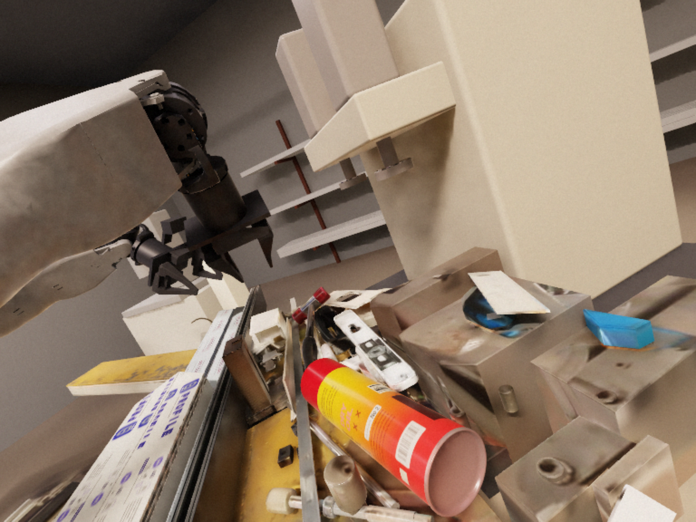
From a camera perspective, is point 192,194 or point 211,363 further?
point 211,363

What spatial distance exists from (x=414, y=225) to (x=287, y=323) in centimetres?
31.9

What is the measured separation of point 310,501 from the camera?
31.3 cm

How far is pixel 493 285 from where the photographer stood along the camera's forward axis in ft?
1.194

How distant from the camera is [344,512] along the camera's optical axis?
0.991 feet

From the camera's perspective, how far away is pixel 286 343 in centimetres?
60.0

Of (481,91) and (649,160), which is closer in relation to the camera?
(481,91)

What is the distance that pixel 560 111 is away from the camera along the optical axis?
41.0 centimetres

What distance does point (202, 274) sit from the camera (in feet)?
2.482

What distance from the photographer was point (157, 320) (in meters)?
2.117

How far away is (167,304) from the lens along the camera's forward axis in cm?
200.1

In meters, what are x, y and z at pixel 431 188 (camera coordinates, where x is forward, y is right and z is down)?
(0.520, 0.123, -0.107)

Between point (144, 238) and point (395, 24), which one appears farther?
point (144, 238)

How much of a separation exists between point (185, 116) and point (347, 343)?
348 millimetres

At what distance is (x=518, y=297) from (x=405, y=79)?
24.9cm

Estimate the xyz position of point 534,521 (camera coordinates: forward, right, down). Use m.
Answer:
(0.220, 0.116, 0.162)

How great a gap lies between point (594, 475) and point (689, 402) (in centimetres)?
10.9
